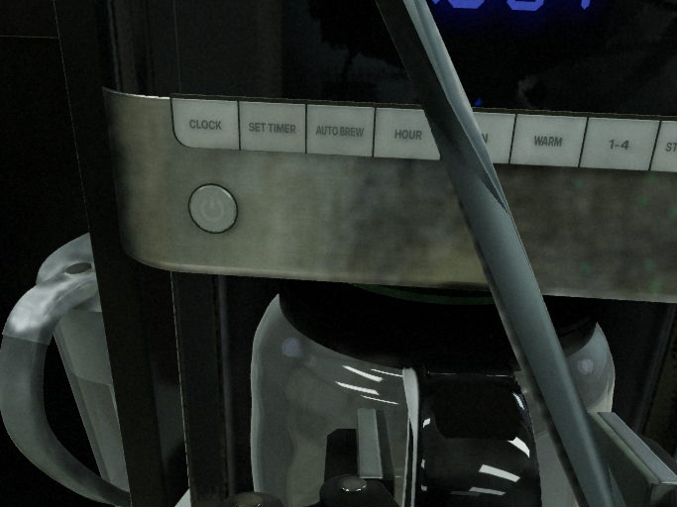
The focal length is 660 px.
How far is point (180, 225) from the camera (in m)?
0.172
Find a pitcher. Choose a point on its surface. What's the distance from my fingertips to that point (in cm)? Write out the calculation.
Where the fingertips would meet: at (480, 439), depth ≈ 16.9 cm
Pitcher: at (15, 387), depth ≈ 44.0 cm
Ahead = object depth − fingertip depth = 44.0 − 16.9 = 27.1 cm
Right of the fingertips ≈ -25.6 cm
Down from the fingertips ≈ 0.8 cm
Total distance = √(ahead² + right² + down²) = √(27.1² + (-25.6)² + 0.8²) = 37.3 cm
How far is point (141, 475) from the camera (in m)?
0.447
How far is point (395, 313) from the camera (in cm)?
21.3
